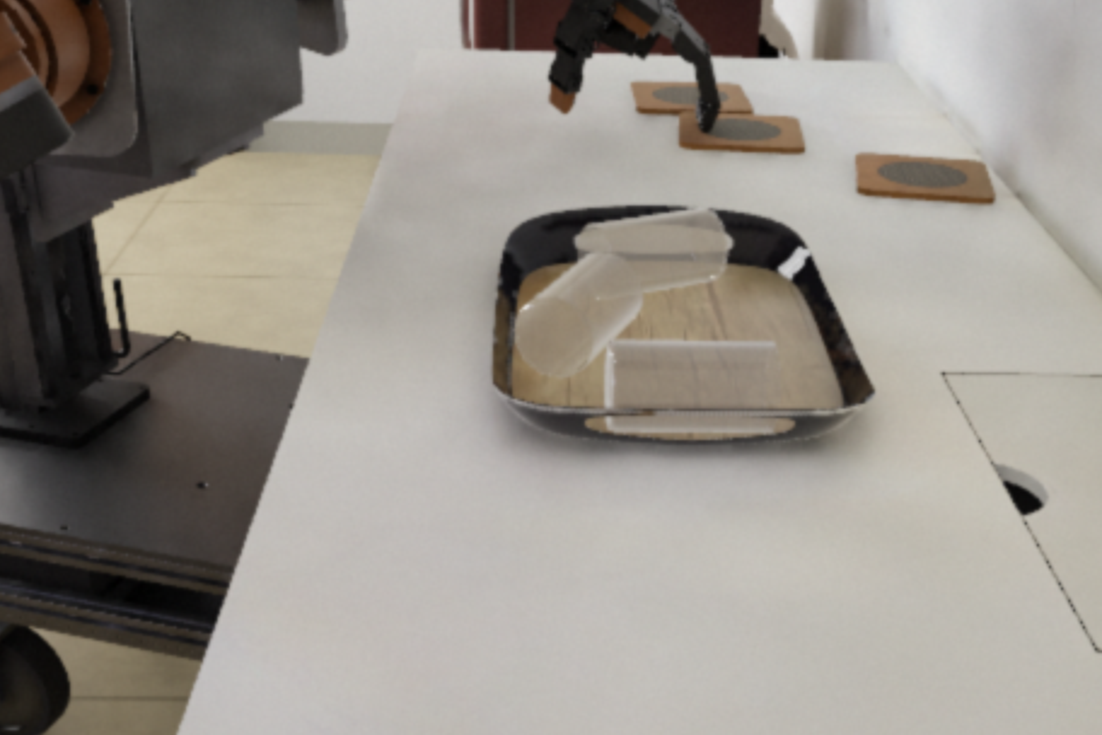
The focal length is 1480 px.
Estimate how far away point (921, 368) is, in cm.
120.2
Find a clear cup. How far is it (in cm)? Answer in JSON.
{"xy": [564, 322], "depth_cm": 111.4}
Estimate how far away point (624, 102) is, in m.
1.918
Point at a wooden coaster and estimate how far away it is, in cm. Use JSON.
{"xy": [721, 134], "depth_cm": 177.4}
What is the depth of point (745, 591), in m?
0.897
